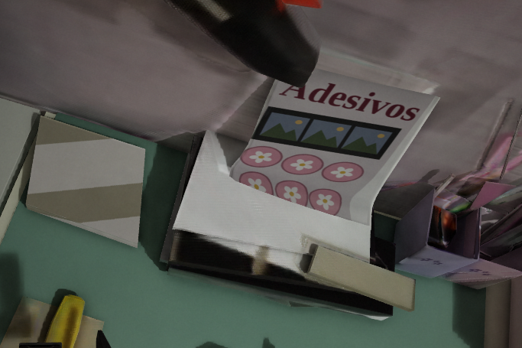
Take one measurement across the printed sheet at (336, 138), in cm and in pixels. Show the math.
Real size ≈ 15.1 cm
Endpoints: (261, 111), (398, 161)
Size in the image = √((398 - 261)² + (161 - 111)²) = 146 px
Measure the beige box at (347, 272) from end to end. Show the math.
Real size ≈ 12.1 cm
Endpoints: (311, 259), (414, 296)
Size in the image = √((414 - 311)² + (296 - 259)²) = 109 px
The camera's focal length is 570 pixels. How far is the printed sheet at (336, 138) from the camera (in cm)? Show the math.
Depth = focal length · real size / size in the image = 570 · 15.1 / 146 = 59.0 cm
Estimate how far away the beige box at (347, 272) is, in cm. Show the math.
Depth = focal length · real size / size in the image = 570 · 12.1 / 109 = 63.3 cm
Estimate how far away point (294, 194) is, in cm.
66.2
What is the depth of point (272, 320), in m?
0.672
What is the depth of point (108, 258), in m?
0.664
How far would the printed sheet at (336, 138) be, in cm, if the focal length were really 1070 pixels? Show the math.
Depth = focal length · real size / size in the image = 1070 · 15.1 / 146 = 110.7 cm
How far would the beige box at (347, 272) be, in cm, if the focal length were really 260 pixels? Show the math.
Depth = focal length · real size / size in the image = 260 · 12.1 / 109 = 28.9 cm
